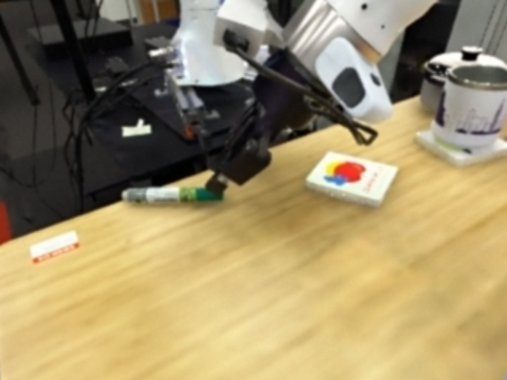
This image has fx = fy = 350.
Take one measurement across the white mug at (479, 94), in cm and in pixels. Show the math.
Actual span ≈ 12.8 cm
Edges: (462, 149), (489, 64)
Span in pixels = √((489 − 462)² + (149 − 64)²) = 89 px
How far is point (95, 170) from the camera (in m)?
2.07
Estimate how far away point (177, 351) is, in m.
0.30
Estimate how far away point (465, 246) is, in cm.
37.9
